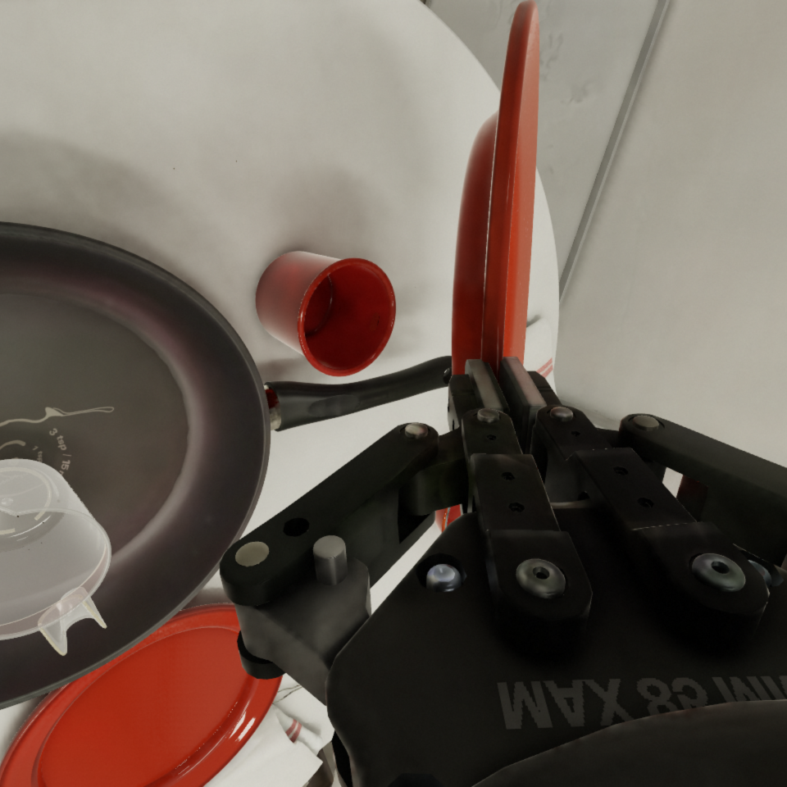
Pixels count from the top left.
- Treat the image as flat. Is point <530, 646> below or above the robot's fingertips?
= below
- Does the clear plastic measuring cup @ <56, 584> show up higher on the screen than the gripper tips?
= no
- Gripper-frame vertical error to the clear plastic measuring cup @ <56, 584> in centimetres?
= down 18.0
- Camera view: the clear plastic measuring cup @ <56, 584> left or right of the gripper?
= left
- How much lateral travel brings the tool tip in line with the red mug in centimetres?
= left 9.4
